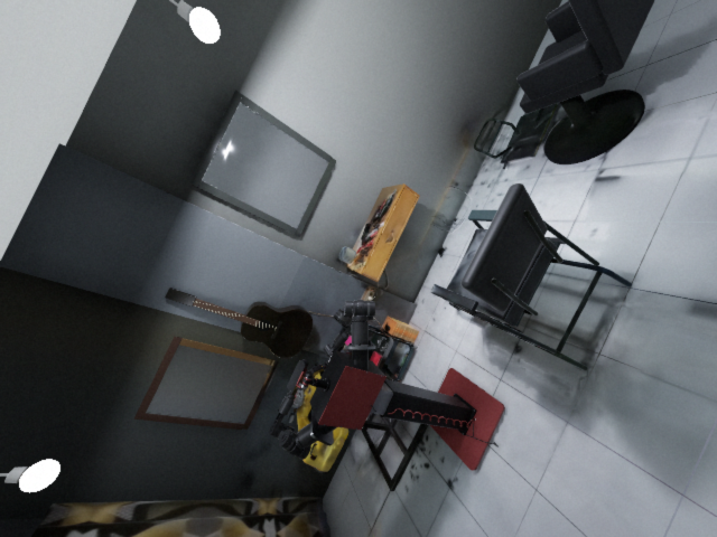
The range from the camera to the guitar seen at (276, 331) is 6 feet.
Given the orange box seen at (398, 327) and the surface at (514, 402), the farther one from the lens is the orange box seen at (398, 327).
The black chair seen at (492, 274) has a depth from the camera of 3 feet.
